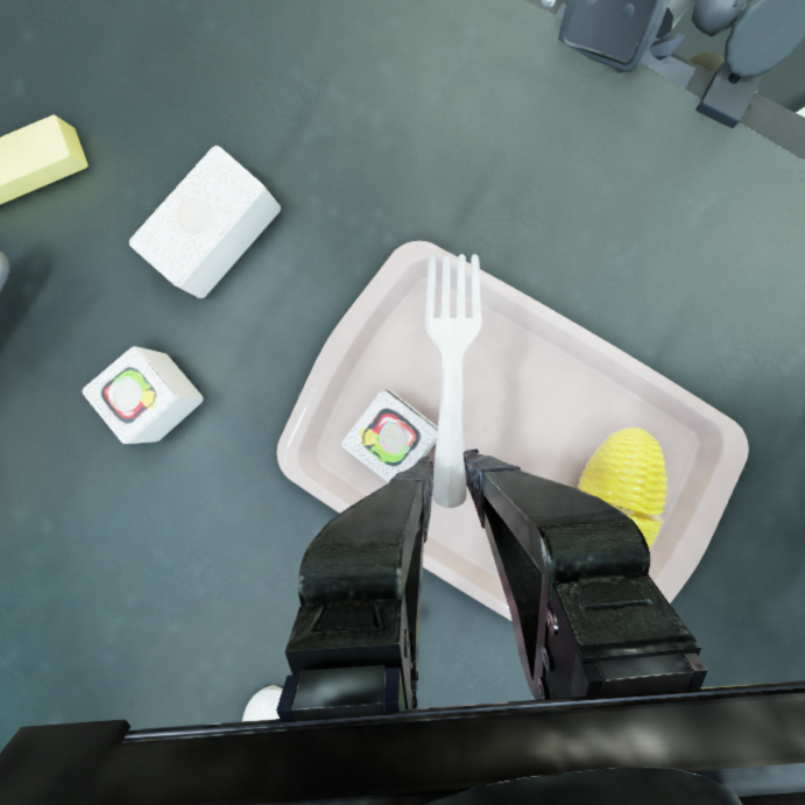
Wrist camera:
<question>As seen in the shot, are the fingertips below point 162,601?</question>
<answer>no</answer>
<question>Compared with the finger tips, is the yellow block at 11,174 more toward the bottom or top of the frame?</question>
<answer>top</answer>
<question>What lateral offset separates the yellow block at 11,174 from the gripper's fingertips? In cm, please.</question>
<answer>24.0 cm left</answer>
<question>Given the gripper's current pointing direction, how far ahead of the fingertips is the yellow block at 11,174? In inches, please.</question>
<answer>roughly 5.1 in</answer>
